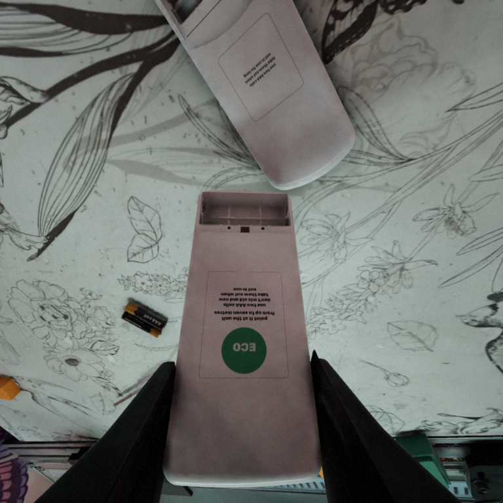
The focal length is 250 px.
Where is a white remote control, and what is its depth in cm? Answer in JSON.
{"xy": [239, 436], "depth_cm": 8.1}
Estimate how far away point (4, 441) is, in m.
0.535
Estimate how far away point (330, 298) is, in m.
0.216
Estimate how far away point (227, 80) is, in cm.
13.8
